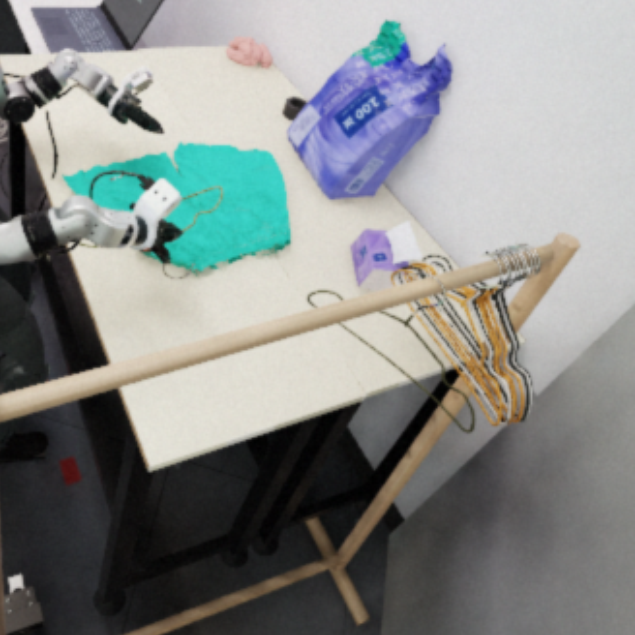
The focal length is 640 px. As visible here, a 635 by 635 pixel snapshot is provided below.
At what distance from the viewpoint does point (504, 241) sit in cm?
133.4

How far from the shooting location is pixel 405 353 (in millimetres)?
1228

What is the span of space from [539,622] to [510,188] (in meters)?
0.723

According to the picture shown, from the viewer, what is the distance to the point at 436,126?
1.395m

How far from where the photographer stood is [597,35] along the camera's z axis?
107.5 cm

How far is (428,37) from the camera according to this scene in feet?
4.421

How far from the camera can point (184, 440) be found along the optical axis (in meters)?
0.969

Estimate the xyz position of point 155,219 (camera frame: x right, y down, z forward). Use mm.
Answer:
(-261, -161, 973)

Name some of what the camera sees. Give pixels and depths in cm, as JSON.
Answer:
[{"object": "large purple package", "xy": [378, 117], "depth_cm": 136.3}, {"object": "small purple tissue pack", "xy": [376, 262], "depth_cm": 127.6}, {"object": "laptop", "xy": [95, 30], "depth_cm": 198.9}]

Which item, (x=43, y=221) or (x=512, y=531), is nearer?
(x=43, y=221)

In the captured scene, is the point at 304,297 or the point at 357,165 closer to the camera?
the point at 304,297

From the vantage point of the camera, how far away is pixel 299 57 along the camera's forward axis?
5.685ft

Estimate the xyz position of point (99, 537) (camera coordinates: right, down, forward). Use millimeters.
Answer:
(-550, 527, 1599)

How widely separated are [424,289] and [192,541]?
1114 mm

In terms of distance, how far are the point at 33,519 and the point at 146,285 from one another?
2.642ft

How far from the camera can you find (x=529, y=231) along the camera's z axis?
1.281 m

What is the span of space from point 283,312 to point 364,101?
0.532 m
